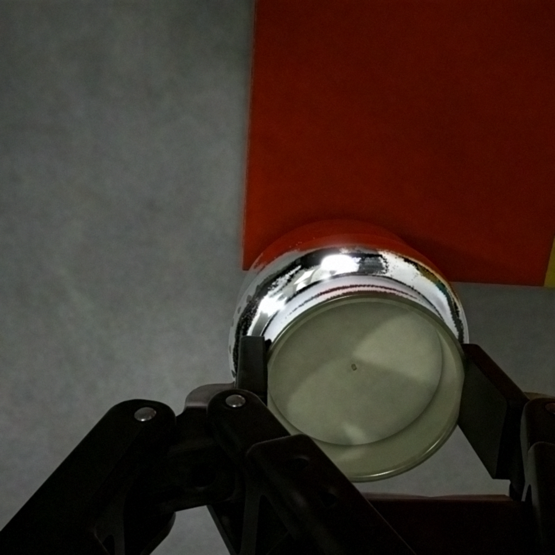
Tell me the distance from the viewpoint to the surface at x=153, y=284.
Around 27.3 cm.
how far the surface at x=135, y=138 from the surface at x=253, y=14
Around 7.6 cm.
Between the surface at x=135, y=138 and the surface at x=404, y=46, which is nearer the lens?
The surface at x=404, y=46.
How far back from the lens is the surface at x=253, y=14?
Around 24.0 cm.
